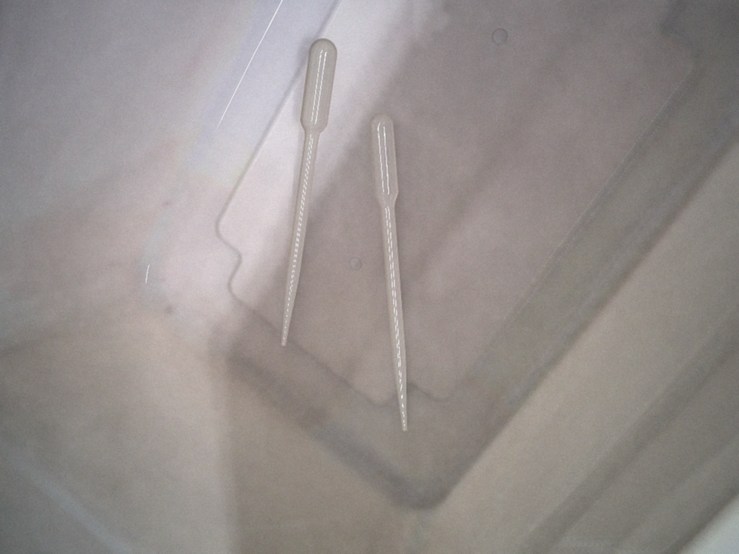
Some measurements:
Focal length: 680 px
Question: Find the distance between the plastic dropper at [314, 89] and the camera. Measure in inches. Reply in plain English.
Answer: From the viewpoint of this photo, the plastic dropper at [314, 89] is 11.1 inches away.

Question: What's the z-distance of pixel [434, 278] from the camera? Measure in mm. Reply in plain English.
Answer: The distance from the camera to pixel [434, 278] is 295 millimeters.

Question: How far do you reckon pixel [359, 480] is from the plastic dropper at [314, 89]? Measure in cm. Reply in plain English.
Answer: Measured in 3D, the distance from pixel [359, 480] to the plastic dropper at [314, 89] is 17.6 centimeters.

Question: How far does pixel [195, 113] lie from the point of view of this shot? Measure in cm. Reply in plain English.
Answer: Looking through the camera, pixel [195, 113] is about 30.3 centimeters away.

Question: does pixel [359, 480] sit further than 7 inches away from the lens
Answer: Yes.

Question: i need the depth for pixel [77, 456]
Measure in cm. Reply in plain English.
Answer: In this image, the depth of pixel [77, 456] is roughly 24.6 centimeters.

